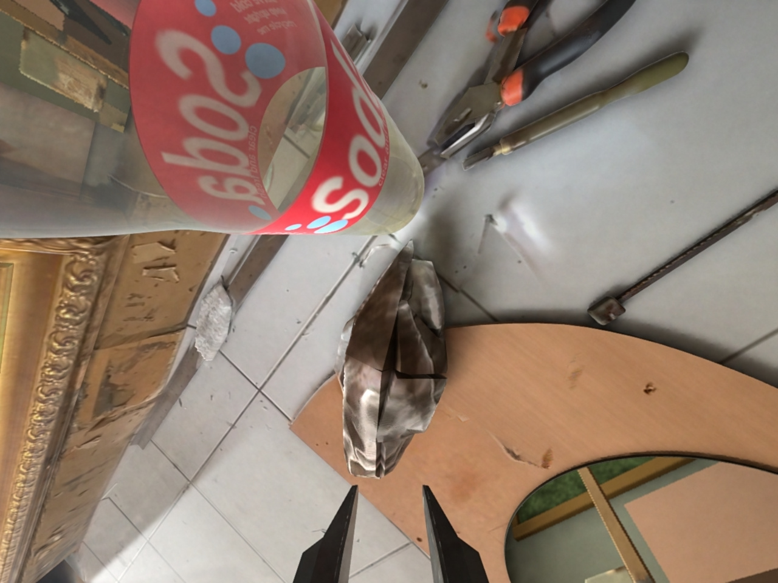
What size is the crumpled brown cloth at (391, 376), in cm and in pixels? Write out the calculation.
Real span: about 18.4 cm
Edge pixels: (385, 268), (396, 465)
Span in the image = sqrt((396 - 385)^2 + (465 - 268)^2) = 197 px
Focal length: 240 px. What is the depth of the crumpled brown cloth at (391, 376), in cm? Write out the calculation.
Distance from the camera = focal length * real span / span in the image = 240 * 18.4 / 197 = 22.4 cm
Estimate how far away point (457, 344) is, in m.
0.250
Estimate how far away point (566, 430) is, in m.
0.237
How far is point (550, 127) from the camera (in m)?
0.189
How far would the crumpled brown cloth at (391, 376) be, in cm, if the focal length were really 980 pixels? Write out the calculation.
Distance from the camera = focal length * real span / span in the image = 980 * 18.4 / 197 = 91.5 cm
